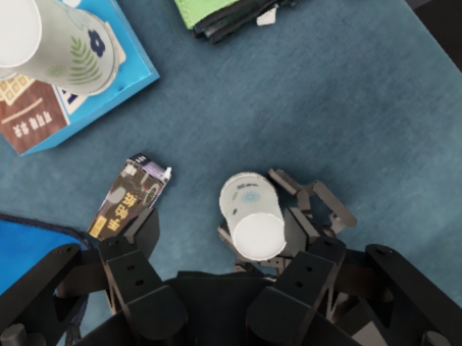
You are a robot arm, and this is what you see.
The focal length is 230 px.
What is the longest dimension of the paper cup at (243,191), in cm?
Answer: In the real world, the longest dimension of the paper cup at (243,191) is about 9.7 cm.
